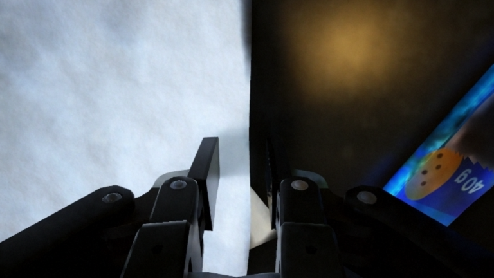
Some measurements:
* **lateral and vertical TCP move to the point at 38,56:** 3.5 in left, 1.8 in up.
* **offset to the point at 418,161, gripper frame:** 3.4 in right, 0.2 in down, 0.2 in forward.
* **the point at 93,153 sideways correction:** 2.9 in left.
* **axial distance tip to the point at 38,56:** 0.4 in.
